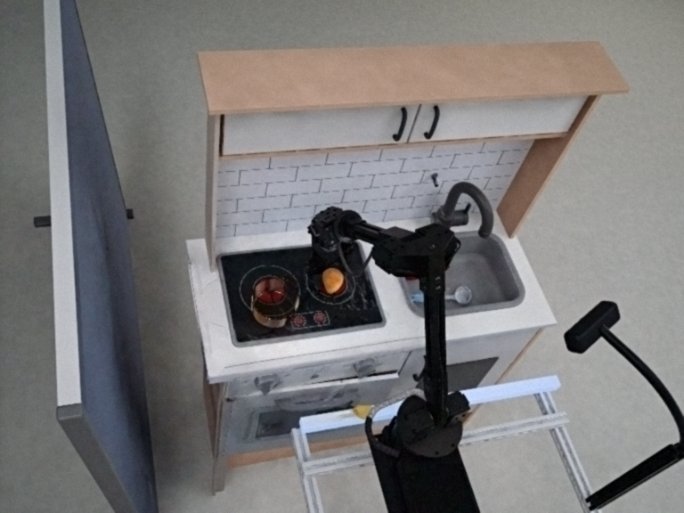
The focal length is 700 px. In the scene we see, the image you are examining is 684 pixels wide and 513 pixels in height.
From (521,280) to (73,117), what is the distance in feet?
2.860

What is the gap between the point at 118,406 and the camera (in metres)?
1.196

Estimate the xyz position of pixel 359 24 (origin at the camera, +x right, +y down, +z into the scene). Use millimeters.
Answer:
(71, -947, 2867)

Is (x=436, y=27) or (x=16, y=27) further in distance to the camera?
(x=436, y=27)

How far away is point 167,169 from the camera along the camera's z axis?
2.262 m

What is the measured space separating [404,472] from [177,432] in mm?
927

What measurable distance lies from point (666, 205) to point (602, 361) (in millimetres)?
778

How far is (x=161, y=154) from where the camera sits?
7.526 ft

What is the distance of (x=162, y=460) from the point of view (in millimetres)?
1734

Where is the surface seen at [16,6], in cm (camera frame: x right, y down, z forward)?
(-119.5, -91.7, 257.9)

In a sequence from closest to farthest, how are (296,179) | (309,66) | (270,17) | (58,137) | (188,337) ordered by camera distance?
(309,66), (58,137), (296,179), (188,337), (270,17)

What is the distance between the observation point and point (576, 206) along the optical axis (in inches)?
97.77

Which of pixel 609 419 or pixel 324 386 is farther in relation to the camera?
pixel 609 419

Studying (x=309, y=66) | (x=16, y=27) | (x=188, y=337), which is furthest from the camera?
(x=16, y=27)

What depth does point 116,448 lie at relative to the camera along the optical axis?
1081mm

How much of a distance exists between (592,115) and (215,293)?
6.776 feet

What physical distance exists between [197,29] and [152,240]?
1.002 metres

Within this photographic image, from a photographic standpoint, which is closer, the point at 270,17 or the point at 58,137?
the point at 58,137

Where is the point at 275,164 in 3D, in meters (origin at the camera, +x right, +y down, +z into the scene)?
(-0.112, -0.155, 1.182)

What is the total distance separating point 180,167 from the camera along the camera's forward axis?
7.465ft

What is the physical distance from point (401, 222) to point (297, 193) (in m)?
0.252

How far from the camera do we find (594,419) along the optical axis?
2.007 meters

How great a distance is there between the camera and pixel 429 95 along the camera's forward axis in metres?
0.987
